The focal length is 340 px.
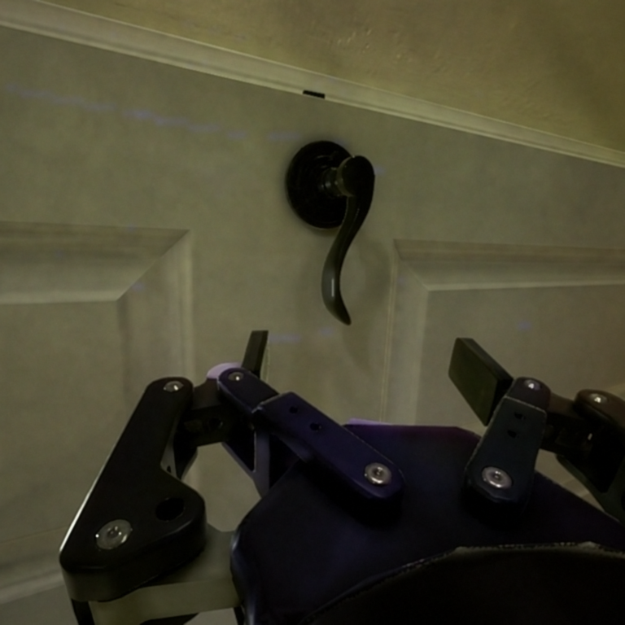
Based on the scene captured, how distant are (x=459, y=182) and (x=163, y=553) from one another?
1.162 ft

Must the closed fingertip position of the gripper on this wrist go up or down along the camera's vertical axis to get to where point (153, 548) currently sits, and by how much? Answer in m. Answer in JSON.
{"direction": "down", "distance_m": 0.026}

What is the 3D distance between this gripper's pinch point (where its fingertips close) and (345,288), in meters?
0.13

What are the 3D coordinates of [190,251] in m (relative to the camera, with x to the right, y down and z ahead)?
(-0.086, -0.043, 0.238)

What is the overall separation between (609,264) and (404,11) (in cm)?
42.9

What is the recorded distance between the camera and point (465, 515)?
0.07 m

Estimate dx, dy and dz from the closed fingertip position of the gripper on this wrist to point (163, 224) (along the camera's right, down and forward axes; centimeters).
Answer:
(-12.3, -7.4, 5.5)

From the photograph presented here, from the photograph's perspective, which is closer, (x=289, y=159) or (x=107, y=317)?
(x=107, y=317)

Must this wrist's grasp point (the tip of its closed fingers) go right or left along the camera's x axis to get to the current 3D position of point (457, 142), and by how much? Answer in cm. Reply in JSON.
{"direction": "right", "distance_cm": 11.2}

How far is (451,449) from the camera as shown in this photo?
8.9 centimetres

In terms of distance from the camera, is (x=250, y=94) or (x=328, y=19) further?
(x=328, y=19)

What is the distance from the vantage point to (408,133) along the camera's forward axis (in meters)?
0.29

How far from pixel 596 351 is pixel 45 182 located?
2.116 feet

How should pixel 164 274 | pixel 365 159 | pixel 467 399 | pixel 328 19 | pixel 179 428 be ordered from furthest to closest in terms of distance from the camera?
pixel 328 19
pixel 164 274
pixel 365 159
pixel 467 399
pixel 179 428

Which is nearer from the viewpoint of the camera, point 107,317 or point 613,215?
point 107,317

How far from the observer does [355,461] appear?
2.93 inches

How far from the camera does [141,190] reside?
8.62 inches

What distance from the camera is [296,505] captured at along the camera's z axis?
0.234ft

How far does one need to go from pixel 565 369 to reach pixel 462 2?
50.5 centimetres

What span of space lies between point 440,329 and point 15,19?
436 millimetres

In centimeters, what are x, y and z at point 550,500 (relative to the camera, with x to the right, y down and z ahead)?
(5.3, 4.2, 7.6)

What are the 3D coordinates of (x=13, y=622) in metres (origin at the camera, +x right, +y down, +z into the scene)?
(-0.209, 0.216, 0.238)

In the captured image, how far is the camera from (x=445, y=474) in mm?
81

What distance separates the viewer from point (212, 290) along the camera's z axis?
25.0 cm

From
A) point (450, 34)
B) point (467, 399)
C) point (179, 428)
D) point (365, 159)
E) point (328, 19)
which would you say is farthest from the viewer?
point (450, 34)

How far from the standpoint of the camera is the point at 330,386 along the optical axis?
0.31 meters

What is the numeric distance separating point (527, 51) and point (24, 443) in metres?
0.74
